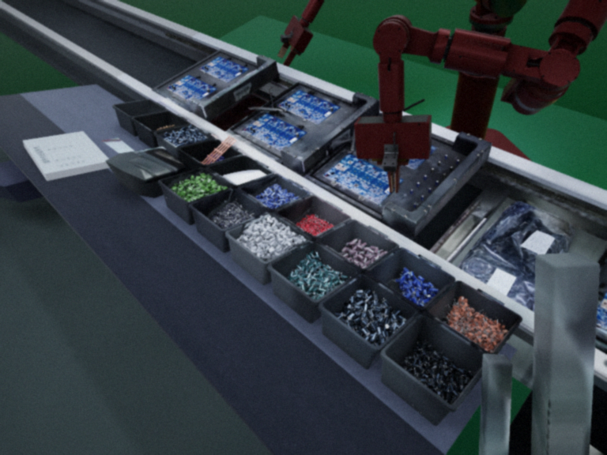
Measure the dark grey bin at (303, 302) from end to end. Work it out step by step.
True size ≈ 12.7 cm
Opposite edges: (283, 302), (331, 251)
Size in pixels = √((331 - 283)² + (302 - 251)²) = 70 px
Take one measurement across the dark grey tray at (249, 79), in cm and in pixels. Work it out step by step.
True size ≈ 31.2 cm
Opposite edges: (179, 105), (265, 56)
Size in pixels = √((265 - 179)² + (105 - 56)²) = 99 px
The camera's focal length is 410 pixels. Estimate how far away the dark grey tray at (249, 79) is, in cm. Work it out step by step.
Depth = focal length × true size / size in pixels = 410 × 31.2 / 99 = 129.2 cm
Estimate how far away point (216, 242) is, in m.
0.817
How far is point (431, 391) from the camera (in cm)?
53.1
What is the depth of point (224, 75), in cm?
134.9
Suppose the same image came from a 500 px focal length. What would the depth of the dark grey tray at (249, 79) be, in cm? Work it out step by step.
Depth = focal length × true size / size in pixels = 500 × 31.2 / 99 = 157.6 cm
